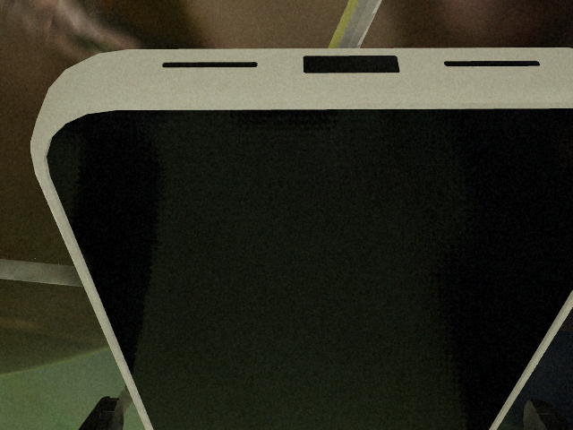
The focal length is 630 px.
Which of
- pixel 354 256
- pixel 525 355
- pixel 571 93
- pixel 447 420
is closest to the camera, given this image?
pixel 571 93

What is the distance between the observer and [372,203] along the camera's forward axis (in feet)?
0.288

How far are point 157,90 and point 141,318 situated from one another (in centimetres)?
5.0

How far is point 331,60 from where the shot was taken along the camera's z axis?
0.077 metres

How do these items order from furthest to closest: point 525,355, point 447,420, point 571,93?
1. point 447,420
2. point 525,355
3. point 571,93

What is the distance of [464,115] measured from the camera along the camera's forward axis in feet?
0.248

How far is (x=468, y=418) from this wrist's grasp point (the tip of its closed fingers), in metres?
0.034

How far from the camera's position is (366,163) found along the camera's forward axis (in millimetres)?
82

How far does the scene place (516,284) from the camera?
0.336 ft

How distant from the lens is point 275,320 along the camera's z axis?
4.36 inches

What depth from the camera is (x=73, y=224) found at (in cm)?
9.1

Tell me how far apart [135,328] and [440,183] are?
60 millimetres

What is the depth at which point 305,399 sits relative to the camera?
0.135 metres

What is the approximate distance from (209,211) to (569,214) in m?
0.051

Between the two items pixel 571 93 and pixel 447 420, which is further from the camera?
pixel 447 420

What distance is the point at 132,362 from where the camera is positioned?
12.2cm

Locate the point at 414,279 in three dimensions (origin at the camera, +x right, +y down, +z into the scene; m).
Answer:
(0.021, 0.010, 0.101)

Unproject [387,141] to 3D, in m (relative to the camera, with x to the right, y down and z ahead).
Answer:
(0.013, -0.009, 0.079)

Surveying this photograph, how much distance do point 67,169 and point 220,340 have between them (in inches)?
1.86

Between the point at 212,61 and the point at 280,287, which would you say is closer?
the point at 212,61

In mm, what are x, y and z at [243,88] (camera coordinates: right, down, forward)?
(-5, -15, 74)

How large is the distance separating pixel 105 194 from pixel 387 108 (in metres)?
0.040

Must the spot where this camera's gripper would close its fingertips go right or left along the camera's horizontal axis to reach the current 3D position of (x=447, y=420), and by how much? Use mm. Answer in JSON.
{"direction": "right", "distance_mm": 28}

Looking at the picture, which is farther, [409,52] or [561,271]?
[561,271]

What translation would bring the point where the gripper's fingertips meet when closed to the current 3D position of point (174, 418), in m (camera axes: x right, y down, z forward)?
(-0.033, 0.009, 0.001)
